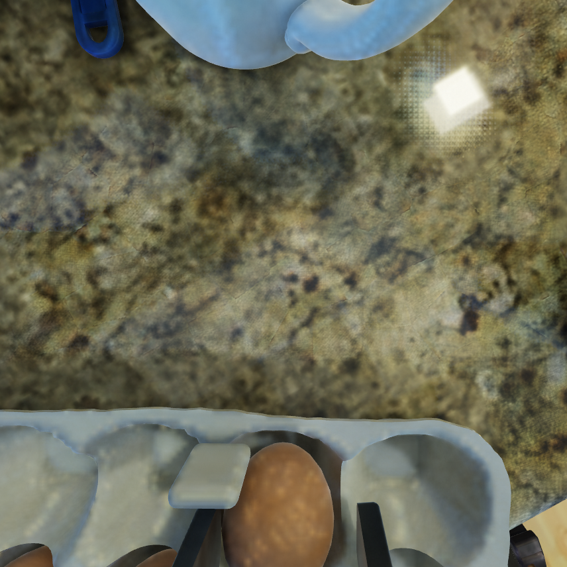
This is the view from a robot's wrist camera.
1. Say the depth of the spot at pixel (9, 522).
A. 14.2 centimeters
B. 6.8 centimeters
A
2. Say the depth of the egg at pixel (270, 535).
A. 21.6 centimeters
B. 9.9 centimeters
B
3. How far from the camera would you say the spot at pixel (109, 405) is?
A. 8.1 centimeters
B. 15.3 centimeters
B
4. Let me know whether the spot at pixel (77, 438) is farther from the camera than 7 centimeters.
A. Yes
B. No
A
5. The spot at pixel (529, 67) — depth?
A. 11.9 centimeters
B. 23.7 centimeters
A
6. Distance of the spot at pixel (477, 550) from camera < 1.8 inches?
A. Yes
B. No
B
